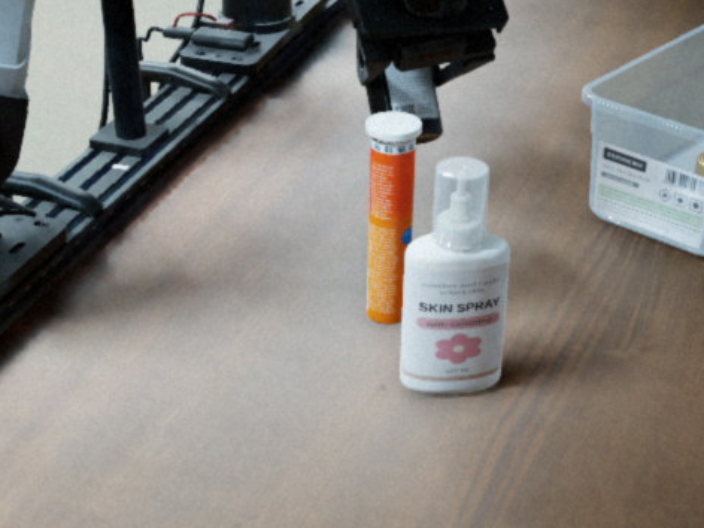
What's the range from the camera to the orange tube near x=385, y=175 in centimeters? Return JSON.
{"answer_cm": 90.0}

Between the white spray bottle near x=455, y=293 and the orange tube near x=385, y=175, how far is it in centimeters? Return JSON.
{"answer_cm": 9.7}

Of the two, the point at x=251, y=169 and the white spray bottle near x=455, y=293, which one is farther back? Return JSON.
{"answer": "point at x=251, y=169"}

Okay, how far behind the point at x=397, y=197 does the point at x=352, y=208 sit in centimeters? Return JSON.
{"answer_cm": 18.6}

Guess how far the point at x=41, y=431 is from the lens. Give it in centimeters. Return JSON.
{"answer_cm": 84.6}

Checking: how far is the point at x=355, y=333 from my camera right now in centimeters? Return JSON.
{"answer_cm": 94.3}

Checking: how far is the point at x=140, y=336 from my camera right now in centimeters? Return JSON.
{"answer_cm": 93.6}

